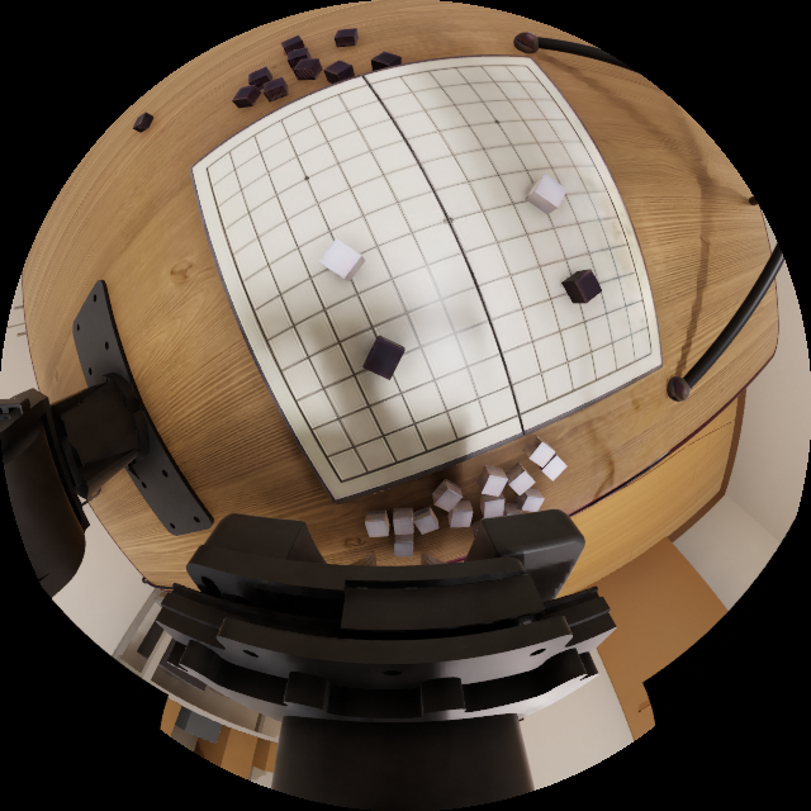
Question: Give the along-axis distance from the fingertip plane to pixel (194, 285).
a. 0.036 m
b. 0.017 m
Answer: b. 0.017 m

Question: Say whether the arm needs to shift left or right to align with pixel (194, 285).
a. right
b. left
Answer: b. left

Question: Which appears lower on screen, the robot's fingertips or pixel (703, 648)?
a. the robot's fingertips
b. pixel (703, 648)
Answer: b. pixel (703, 648)

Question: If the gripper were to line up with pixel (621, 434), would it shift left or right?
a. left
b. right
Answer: b. right

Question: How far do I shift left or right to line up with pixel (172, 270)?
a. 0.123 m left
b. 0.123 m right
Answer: a. 0.123 m left

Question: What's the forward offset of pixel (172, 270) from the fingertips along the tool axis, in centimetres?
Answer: 1.7 cm

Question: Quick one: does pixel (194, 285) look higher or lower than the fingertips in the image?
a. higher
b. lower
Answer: a. higher

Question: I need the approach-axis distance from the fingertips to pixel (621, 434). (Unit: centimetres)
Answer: 1.0 cm

